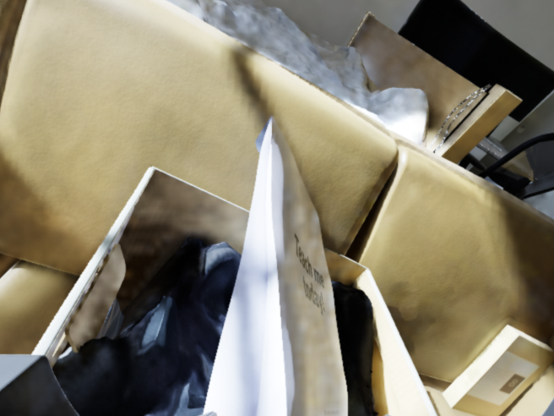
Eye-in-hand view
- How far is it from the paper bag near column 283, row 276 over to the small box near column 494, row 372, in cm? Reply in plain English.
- Straight-line distance, the paper bag near column 283, row 276 to the small box near column 494, row 372: 71.2 centimetres.
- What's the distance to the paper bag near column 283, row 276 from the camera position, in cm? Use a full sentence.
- The paper bag near column 283, row 276 has a depth from the camera of 23.4 centimetres.
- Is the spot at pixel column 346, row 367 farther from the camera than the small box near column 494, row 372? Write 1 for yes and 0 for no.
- 0
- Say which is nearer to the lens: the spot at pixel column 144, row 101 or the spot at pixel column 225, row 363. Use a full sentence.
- Between the spot at pixel column 144, row 101 and the spot at pixel column 225, row 363, the one more in the foreground is the spot at pixel column 225, row 363.
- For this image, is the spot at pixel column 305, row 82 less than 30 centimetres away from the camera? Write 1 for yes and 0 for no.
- 0
